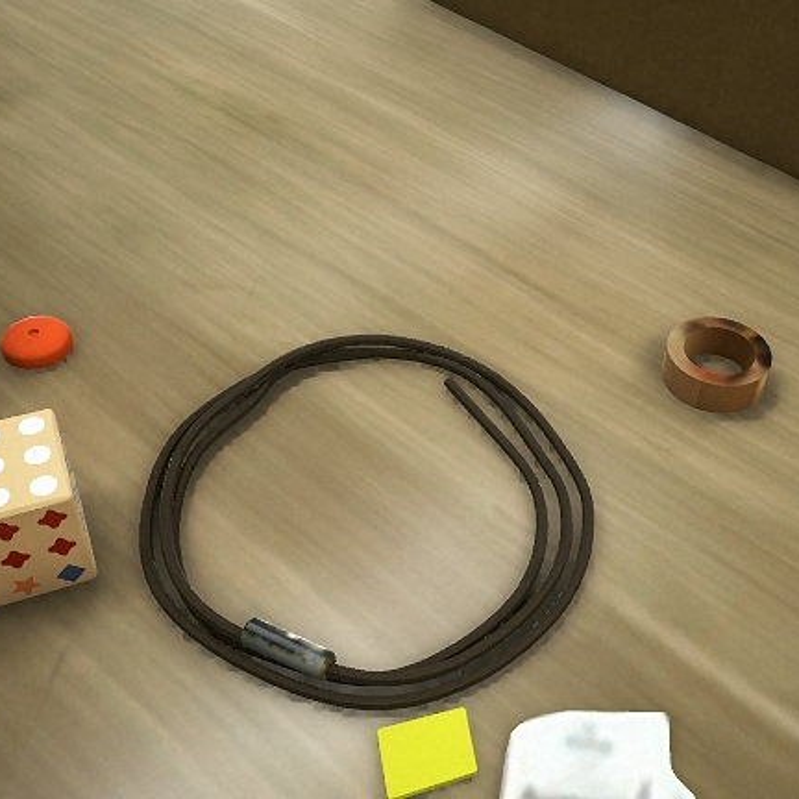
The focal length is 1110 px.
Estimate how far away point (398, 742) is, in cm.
43.9
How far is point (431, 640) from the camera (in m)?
0.478
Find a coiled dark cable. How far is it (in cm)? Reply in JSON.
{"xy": [298, 657], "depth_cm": 45.1}
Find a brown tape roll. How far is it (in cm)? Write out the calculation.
Position in the image: (711, 398)
Opposite edges: (666, 352), (767, 377)
Size in pixels = sqrt((767 - 666)**2 + (377 - 352)**2) = 104 px
Physical size ~ 5.5 cm
Distance = focal length * physical size / size in pixels = 1110 * 5.5 / 104 = 58.7 cm
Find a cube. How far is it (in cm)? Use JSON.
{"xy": [17, 529], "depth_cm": 45.2}
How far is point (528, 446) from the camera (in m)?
0.561
